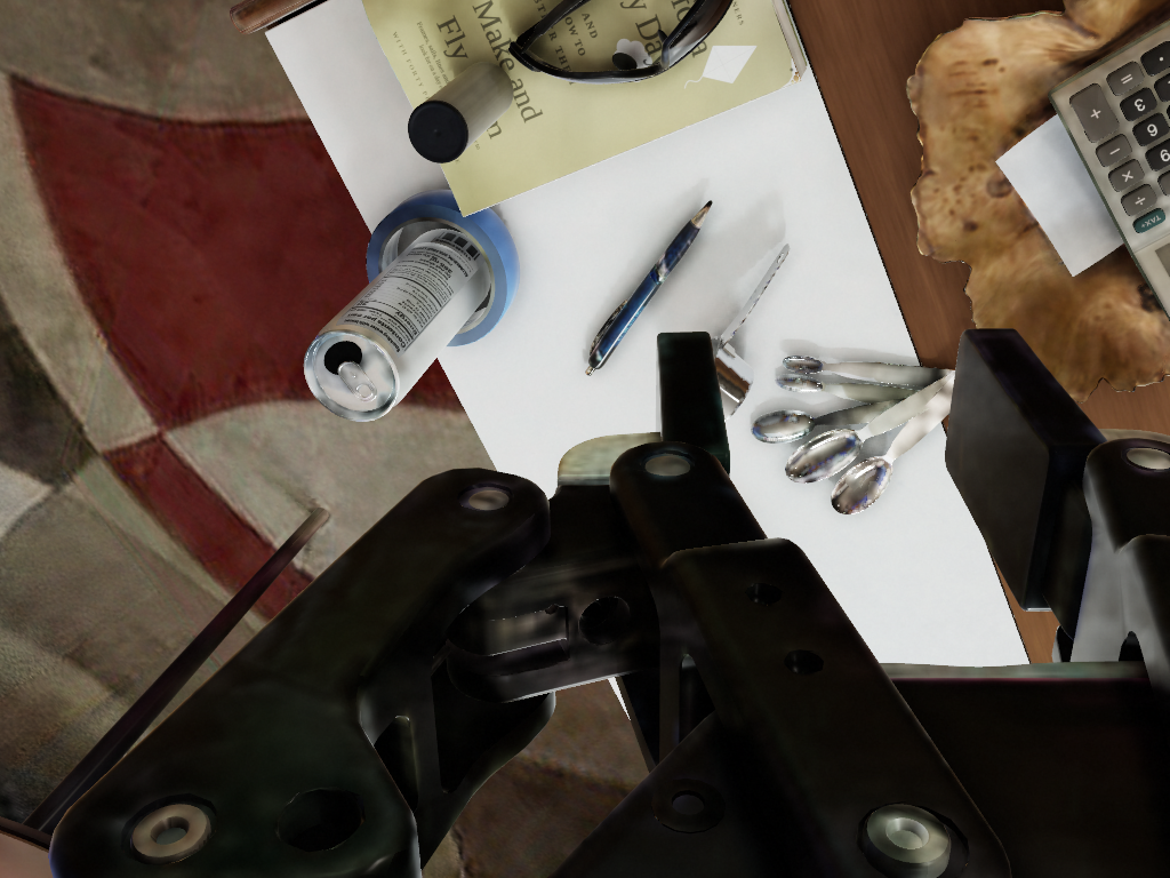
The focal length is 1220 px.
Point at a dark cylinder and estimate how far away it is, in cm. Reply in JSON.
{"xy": [494, 90], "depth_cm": 64.6}
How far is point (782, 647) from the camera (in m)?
0.09
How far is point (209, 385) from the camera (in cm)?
139.2
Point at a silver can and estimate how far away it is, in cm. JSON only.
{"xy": [374, 381], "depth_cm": 64.9}
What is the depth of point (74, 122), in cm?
126.7
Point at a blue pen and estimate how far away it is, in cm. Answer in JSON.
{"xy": [681, 247], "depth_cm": 71.9}
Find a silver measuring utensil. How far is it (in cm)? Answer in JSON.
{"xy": [730, 373], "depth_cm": 72.2}
